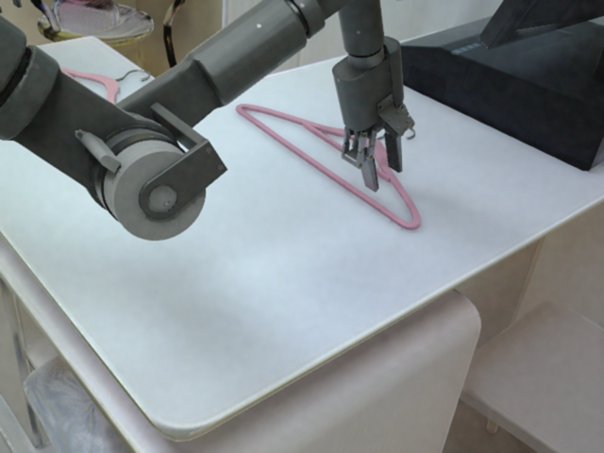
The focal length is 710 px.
How far do you reckon the point at x=172, y=104 is from the hanger near x=383, y=164? Answer in cm. Digits only.

47.4

Checking: how far is the hanger near x=383, y=164 from my camera right now? Answer in cm. Digits only.

106.1

What distance is the point at x=511, y=413 from the camera at? Answer in cm. Digits only.

113.3

Depth of the point at x=577, y=50 from the viewer? Answer in cm. Digits only.

127.3

